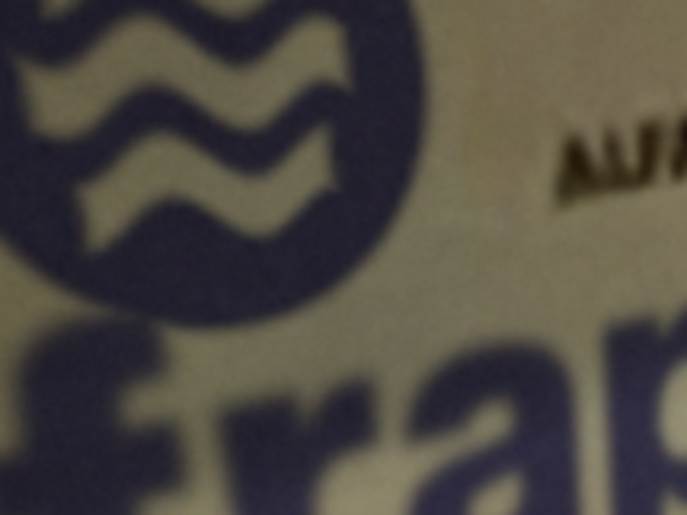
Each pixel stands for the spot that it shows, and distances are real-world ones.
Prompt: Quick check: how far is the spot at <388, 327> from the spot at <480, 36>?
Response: 0.03 m.

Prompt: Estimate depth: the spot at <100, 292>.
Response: 0.06 m.

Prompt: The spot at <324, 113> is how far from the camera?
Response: 0.07 m.

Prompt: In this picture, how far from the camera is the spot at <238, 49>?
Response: 0.06 m.

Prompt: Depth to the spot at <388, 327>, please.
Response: 0.07 m.

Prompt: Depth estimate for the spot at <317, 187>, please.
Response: 0.07 m.

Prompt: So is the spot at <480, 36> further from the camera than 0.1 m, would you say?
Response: No.

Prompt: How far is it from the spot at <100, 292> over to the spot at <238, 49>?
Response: 0.02 m.

